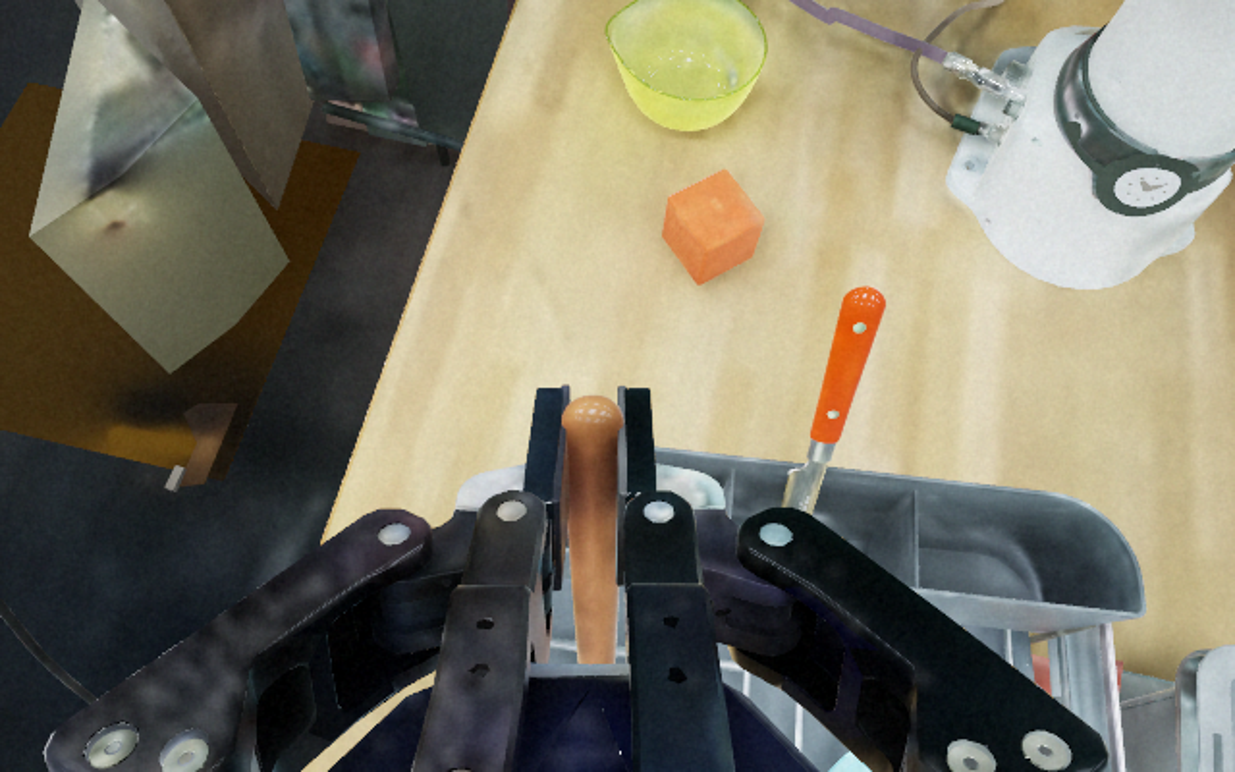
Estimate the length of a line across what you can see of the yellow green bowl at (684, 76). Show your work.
Physical size ≈ 11.3 cm
Edges: (617, 65), (762, 65)
Size in pixels = 762 − 617 = 145 px
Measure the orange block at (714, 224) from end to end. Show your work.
Physical size ≈ 7.1 cm
Edges: (670, 248), (754, 203)
Size in pixels = √((754 − 670)² + (248 − 203)²) = 95 px
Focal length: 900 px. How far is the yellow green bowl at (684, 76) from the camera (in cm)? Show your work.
Depth = focal length × physical size / size in pixels = 900 × 11.3 / 145 = 70.1 cm
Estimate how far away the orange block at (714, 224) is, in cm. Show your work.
Depth = focal length × physical size / size in pixels = 900 × 7.1 / 95 = 67.3 cm
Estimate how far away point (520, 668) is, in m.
0.11
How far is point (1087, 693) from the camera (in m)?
0.47
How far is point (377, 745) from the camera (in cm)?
11.3
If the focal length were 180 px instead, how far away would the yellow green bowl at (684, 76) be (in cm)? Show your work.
Depth = focal length × physical size / size in pixels = 180 × 11.3 / 145 = 14.0 cm
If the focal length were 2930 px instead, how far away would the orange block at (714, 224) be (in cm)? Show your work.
Depth = focal length × physical size / size in pixels = 2930 × 7.1 / 95 = 219.0 cm
